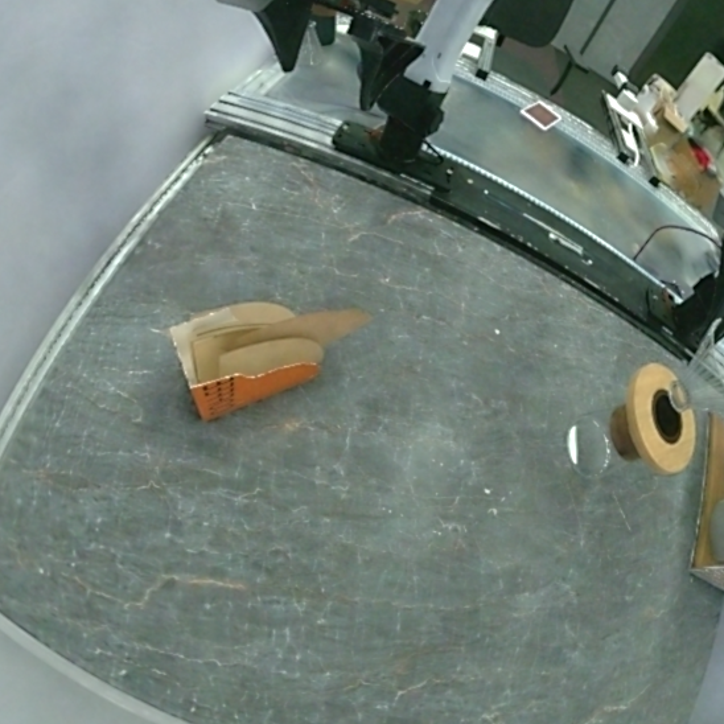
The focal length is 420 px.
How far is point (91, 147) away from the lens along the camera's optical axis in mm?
361

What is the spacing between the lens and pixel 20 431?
0.334 metres

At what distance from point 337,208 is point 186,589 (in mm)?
493

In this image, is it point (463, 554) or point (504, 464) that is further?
point (504, 464)

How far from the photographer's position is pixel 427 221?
1.874 feet

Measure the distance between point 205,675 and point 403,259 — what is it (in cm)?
53.0

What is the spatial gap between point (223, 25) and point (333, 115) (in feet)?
0.785

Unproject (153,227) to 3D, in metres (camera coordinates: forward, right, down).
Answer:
(0.463, -0.259, -0.172)

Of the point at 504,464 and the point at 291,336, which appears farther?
the point at 504,464

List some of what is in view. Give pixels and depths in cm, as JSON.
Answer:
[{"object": "orange coffee filter holder", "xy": [214, 395], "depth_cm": 32.6}, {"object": "round wooden dripper stand", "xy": [671, 436], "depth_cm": 36.5}, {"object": "wire shelf", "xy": [710, 571], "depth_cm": 46.7}]

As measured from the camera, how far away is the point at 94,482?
1.121ft

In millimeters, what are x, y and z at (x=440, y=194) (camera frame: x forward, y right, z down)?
(599, 124, -254)

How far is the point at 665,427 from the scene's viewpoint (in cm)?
38.7

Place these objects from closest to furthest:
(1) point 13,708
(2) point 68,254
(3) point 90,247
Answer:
(1) point 13,708 < (2) point 68,254 < (3) point 90,247

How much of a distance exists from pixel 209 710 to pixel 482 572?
318 millimetres

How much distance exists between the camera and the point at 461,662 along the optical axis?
1.189 ft

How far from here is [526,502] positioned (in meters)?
0.449

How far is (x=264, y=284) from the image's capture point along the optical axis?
1.541 ft
